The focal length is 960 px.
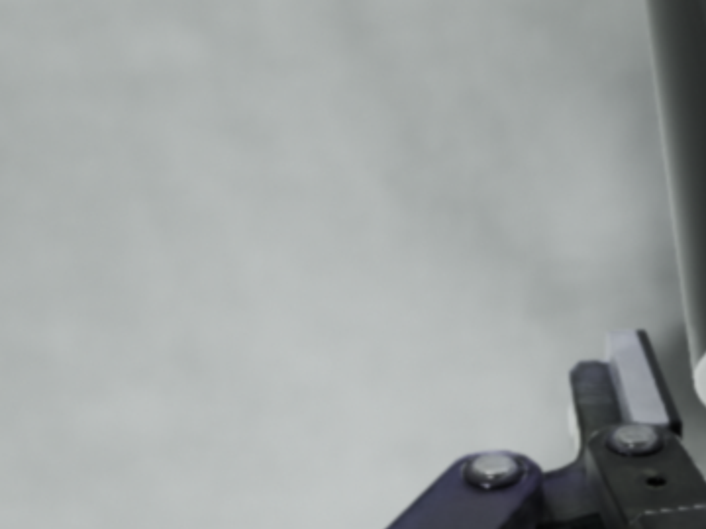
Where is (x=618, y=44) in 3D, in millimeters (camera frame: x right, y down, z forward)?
(66, -55, 235)

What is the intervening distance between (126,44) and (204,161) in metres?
0.033

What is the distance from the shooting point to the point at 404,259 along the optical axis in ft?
0.663

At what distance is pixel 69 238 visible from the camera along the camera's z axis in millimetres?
196

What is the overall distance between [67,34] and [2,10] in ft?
0.046

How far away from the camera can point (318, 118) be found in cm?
21.5

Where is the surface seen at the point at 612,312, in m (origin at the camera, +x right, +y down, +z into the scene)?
(0.056, 0.010, 0.202)

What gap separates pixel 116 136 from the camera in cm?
20.7

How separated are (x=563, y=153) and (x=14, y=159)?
116 mm

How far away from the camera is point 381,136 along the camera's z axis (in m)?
0.215

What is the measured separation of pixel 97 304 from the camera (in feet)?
0.625

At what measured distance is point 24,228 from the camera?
196 mm

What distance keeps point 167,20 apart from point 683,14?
112 mm

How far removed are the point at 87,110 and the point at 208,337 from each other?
0.185ft

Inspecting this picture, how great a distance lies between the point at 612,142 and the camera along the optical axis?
22.2cm

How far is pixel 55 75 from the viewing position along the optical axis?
0.212 m

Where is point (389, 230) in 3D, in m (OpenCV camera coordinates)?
(0.008, -0.007, 0.205)
